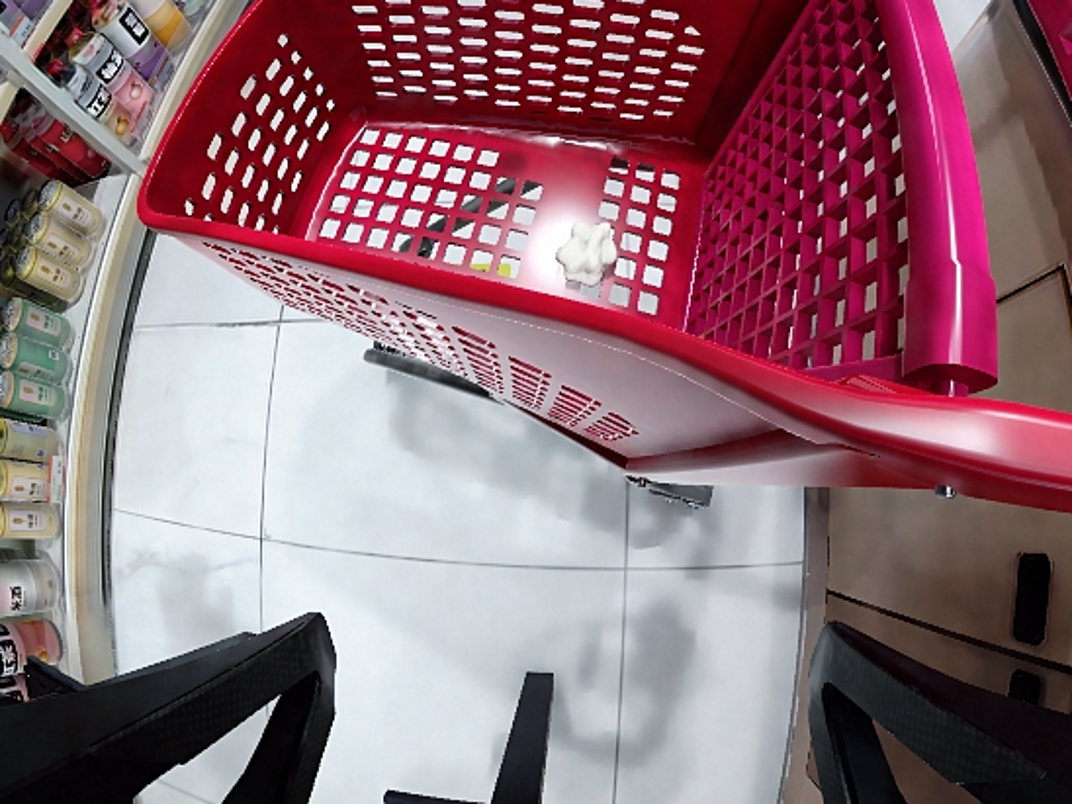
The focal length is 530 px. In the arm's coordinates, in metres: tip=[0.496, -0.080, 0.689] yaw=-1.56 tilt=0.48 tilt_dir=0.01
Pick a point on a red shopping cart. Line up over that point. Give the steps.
Red shopping cart: pixel (668, 394)
Where the gripper would land: (573, 511)
Error right in the picture ~ 0.037 m
Error up in the picture ~ 0.070 m
Picture right, in the arm's axes = (cos(yaw), sin(yaw)) = (cos(-1.56), sin(-1.56)) = (0.011, -1.000)
Picture up, in the arm's axes = (-sin(yaw), cos(yaw)) = (1.000, 0.011)
Move = error right * picture right + error up * picture up = 0.037 * (0.011, -1.000) + 0.070 * (1.000, 0.011) = (0.070, -0.036) m
Target = tip + move = (0.496, -0.080) + (0.070, -0.036) = (0.566, -0.116) m
Length of the move = sqrt(0.070**2 + (-0.036)**2) = 0.079 m
Lined up before the move (within 0.02 m)? 0.079 >= 0.02, so no
